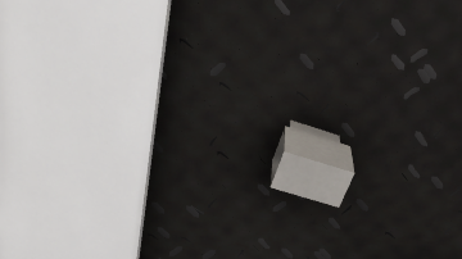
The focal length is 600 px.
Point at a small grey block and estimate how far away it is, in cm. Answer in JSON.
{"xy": [303, 150], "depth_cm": 16.9}
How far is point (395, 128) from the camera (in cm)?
18.9
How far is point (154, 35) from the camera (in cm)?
16.8
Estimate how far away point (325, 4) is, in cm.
17.0
